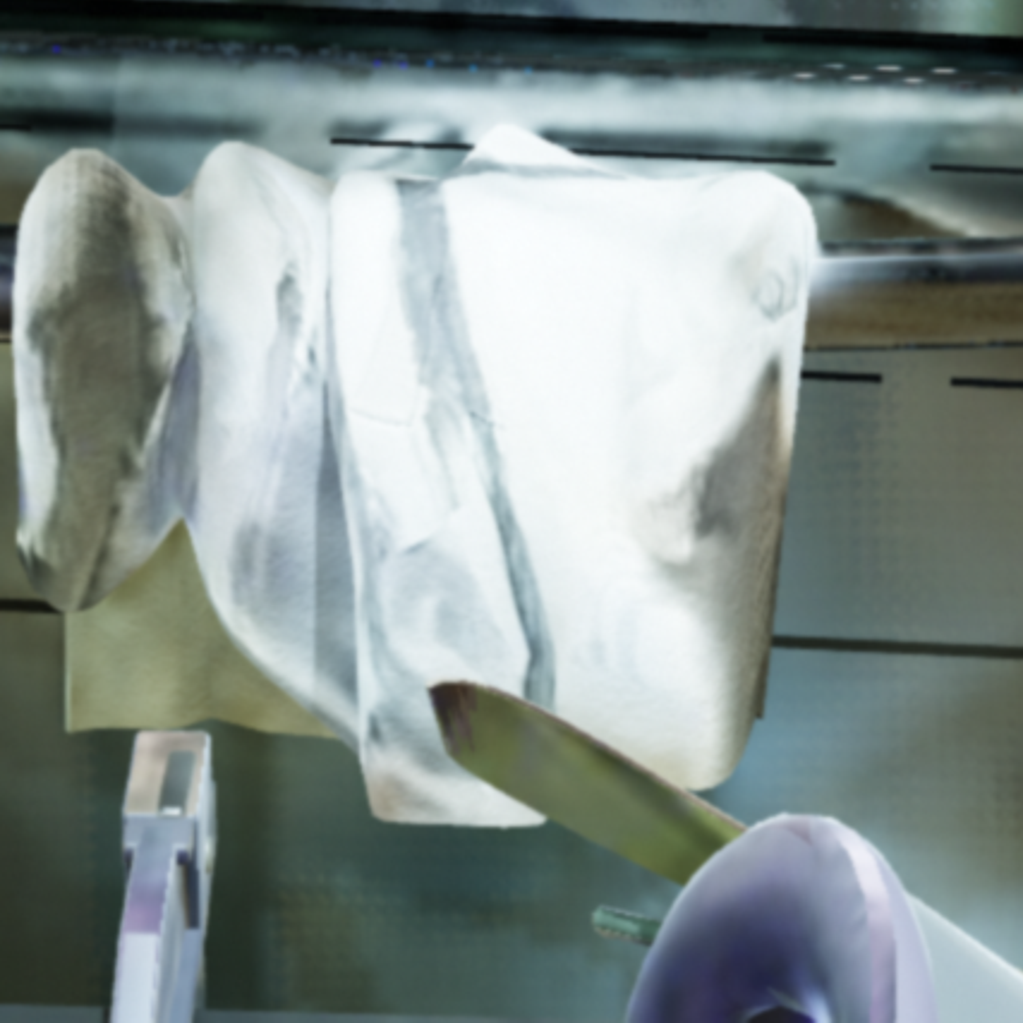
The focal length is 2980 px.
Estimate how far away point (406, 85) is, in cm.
75.6
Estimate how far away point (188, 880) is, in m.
0.55
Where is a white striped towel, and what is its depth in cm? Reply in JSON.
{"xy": [465, 394], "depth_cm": 65.9}
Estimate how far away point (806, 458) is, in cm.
79.8
